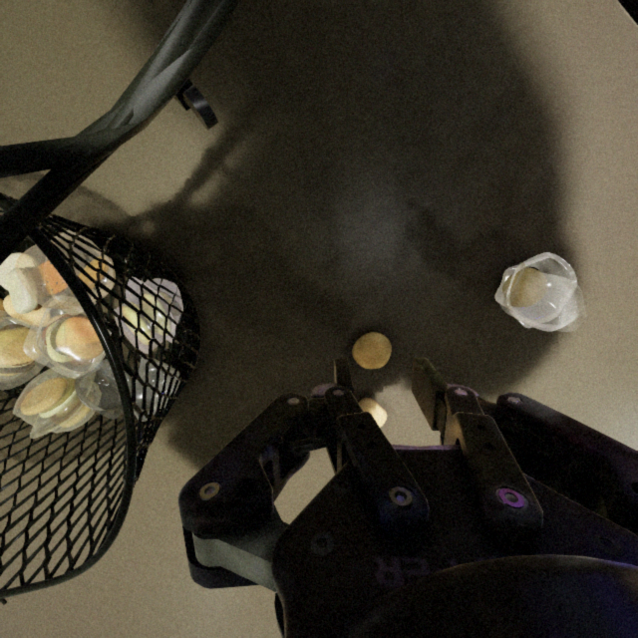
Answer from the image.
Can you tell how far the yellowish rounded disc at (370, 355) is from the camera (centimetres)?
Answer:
~18.8 cm
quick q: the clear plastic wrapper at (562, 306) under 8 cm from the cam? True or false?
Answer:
false
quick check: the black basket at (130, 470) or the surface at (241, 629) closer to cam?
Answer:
the black basket at (130, 470)
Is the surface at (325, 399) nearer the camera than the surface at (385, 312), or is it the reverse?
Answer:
the surface at (325, 399)
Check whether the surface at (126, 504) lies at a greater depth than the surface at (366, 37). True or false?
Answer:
false
